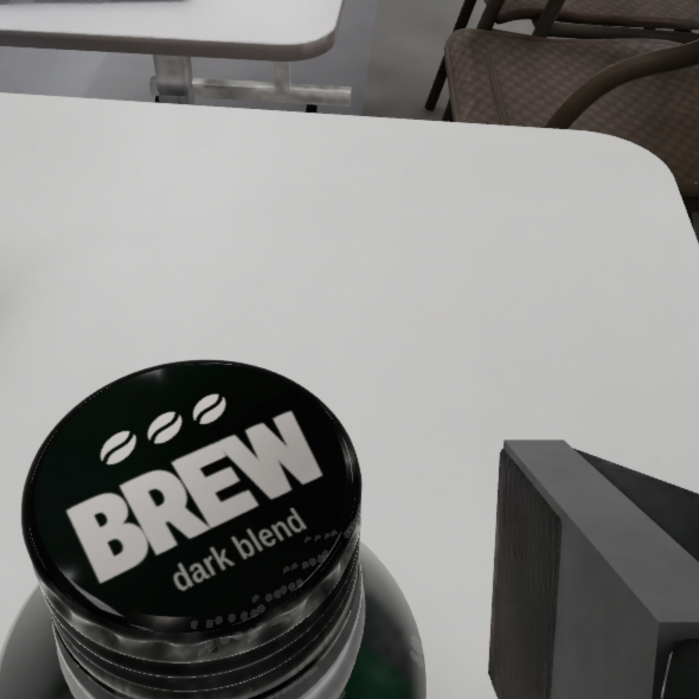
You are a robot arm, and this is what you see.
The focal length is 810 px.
<question>What's the range from the camera to the point at 652,90 (cm)? Number only.</question>
<answer>126.6</answer>
<question>What's the camera's distance to the point at 305,532 (cm)? Number only.</question>
<answer>7.9</answer>
<question>Given the point at 270,531 and the point at 536,173, return the one closer to the camera.</question>
<answer>point at 270,531</answer>
<question>Quick one: depth of the point at 121,39 (cm)? Number only.</question>
<answer>71.0</answer>
<question>Is the point at 262,145 or is the point at 348,485 the farther one from the camera?</question>
<answer>point at 262,145</answer>
<question>What's the 3D distance the point at 652,90 to the point at 121,39 (cm)? Number only.</question>
<answer>87.1</answer>
